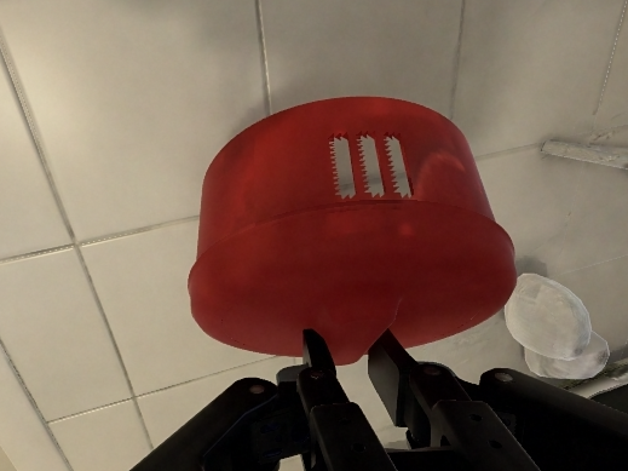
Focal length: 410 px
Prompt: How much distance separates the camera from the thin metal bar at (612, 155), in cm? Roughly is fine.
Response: 25 cm

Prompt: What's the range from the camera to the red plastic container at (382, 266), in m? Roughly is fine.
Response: 0.12 m

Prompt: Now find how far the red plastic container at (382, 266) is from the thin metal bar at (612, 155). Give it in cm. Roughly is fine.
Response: 23 cm

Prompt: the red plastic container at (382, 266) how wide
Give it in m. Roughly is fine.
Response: 0.10 m

